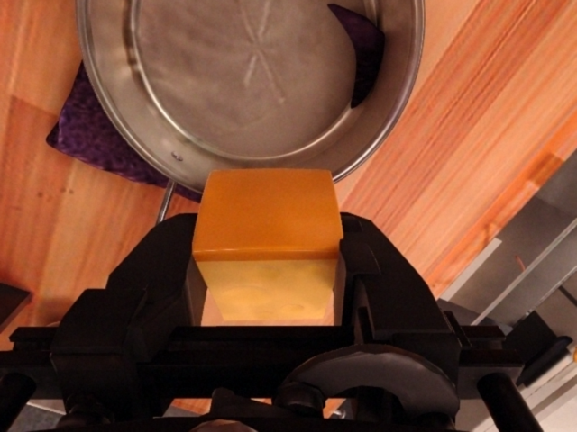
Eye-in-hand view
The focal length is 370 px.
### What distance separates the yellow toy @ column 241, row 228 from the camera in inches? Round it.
About 4 inches.

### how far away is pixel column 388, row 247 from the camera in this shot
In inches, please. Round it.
About 3 inches.

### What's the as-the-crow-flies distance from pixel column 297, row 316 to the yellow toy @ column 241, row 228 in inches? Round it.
About 2 inches.

